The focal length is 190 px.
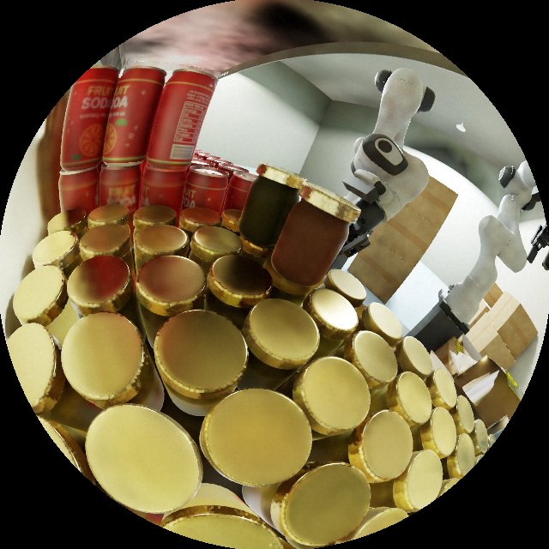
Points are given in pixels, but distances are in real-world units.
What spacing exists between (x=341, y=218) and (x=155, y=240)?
0.145 m

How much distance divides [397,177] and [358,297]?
0.316m

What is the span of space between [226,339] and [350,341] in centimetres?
9.0

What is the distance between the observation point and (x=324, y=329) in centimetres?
13.4

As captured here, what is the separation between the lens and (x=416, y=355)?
0.136 meters

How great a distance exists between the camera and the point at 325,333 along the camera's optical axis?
0.441ft

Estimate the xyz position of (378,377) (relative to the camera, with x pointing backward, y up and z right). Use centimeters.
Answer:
(-10.4, -7.1, 7.2)

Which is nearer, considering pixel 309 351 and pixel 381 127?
pixel 309 351

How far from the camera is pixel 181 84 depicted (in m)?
0.103

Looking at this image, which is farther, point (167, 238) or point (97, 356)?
point (167, 238)

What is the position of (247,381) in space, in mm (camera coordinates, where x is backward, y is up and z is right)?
(-122, -77, -19)

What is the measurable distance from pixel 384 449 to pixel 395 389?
0.049 meters

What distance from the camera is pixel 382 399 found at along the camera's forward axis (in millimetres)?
110

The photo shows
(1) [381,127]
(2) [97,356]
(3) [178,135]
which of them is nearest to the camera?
(2) [97,356]

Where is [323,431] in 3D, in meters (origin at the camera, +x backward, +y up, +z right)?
(-0.073, -0.081, 0.026)

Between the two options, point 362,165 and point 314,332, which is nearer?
point 314,332

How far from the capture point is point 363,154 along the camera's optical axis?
32.7 cm

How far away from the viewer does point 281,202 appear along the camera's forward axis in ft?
0.524

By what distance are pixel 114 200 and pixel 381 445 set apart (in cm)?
31.7

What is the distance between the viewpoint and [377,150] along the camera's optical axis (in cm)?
29.3

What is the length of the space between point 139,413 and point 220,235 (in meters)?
0.159

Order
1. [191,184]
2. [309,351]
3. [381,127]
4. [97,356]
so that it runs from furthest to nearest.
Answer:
[381,127]
[191,184]
[309,351]
[97,356]

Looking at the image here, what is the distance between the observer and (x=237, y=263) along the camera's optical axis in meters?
0.150
